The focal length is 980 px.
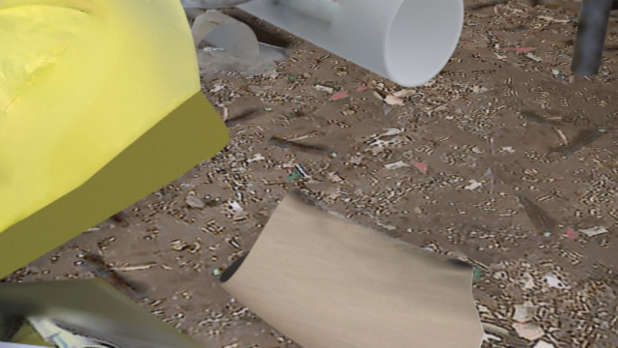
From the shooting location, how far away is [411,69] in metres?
1.039

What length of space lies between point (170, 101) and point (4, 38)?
0.441 feet

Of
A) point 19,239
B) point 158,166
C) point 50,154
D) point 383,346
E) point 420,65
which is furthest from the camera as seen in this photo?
point 420,65

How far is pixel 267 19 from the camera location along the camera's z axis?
43.59 inches

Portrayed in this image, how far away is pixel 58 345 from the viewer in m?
0.628

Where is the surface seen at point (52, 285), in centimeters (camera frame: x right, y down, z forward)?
(-18.1, 7.9, 69.4)

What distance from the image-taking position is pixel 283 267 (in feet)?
2.039

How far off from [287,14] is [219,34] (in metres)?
0.083

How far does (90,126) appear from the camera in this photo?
2.210 ft

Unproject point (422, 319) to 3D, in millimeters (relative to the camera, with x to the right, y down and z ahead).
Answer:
(65, 84, 565)

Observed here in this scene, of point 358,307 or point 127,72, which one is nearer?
point 358,307

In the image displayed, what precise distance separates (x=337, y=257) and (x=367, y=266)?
0.070 ft

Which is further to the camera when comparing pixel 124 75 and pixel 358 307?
pixel 124 75

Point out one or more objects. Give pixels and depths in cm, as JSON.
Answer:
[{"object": "short tan pipe", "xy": [303, 265], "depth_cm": 61.6}]

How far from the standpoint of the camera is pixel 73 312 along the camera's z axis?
0.664m

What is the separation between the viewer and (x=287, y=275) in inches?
24.37

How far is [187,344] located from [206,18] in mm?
446

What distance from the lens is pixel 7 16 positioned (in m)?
0.666
